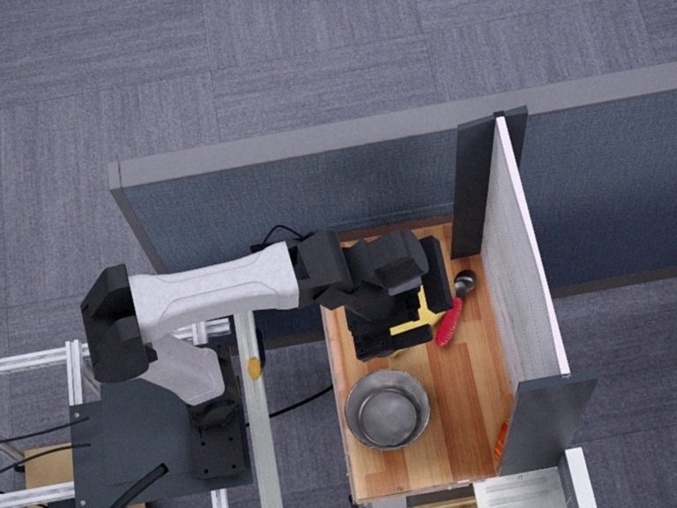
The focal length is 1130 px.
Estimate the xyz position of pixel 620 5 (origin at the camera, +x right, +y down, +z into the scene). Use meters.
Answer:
(0.650, -0.572, 2.600)

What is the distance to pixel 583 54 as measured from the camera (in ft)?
8.382

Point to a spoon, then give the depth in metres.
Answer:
(443, 332), 1.664 metres

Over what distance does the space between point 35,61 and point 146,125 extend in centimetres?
33.5

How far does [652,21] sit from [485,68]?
1.315 feet

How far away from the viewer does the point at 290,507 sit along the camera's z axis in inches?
86.30

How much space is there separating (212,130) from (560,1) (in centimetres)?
85.8

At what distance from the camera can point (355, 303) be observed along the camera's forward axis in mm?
1338

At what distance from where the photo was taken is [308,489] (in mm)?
2204

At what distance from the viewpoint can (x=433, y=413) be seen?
5.355 ft

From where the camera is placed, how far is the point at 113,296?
1.241 metres

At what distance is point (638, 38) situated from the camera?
256.1 cm

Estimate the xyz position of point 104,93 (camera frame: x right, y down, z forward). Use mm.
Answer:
(-541, -372, 2606)

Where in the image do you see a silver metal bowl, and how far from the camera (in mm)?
(390,397), 1645 mm

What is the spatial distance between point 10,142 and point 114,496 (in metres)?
1.212

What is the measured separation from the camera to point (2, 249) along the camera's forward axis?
2.463 meters

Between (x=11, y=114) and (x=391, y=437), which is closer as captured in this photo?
(x=391, y=437)

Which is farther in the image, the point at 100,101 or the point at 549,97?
the point at 100,101
